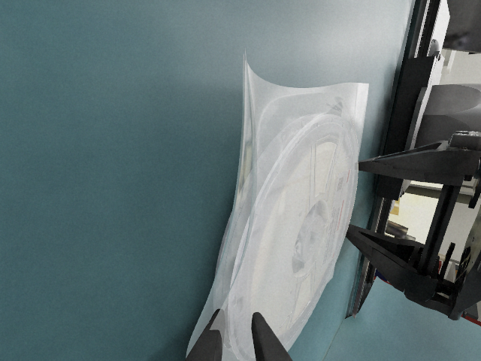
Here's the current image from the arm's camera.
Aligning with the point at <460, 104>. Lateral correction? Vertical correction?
In the plane normal to the approach direction, the tool must move to align with the point at <460, 104> by 0.274 m to the right and 0.098 m up.
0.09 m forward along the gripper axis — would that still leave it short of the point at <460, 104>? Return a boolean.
true
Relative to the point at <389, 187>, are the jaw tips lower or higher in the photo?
The jaw tips are lower in the photo.
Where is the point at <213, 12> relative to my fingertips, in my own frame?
The fingertips will meet the point at <213, 12> after a gripper-frame move of 0.008 m to the left, 0.128 m up and 0.016 m forward.
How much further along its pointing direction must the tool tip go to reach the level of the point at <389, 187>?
Looking down the gripper's axis, the fingertips are behind the point at <389, 187> by 0.222 m.
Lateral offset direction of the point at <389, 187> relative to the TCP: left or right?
To bring the tool in line with the point at <389, 187>, nudge it right.
